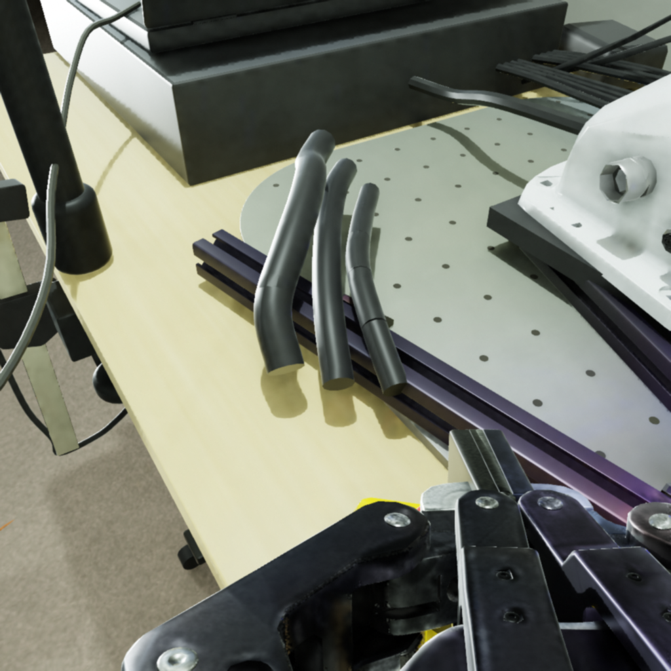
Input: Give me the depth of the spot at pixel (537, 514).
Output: 11.9 cm
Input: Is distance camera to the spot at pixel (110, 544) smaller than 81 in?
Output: yes
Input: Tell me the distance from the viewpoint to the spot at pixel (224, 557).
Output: 27.2 cm
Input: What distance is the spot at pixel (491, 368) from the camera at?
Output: 34.9 cm
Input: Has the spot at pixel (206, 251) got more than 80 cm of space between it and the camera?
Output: no
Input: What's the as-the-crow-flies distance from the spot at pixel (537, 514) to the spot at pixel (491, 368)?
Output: 23.5 cm
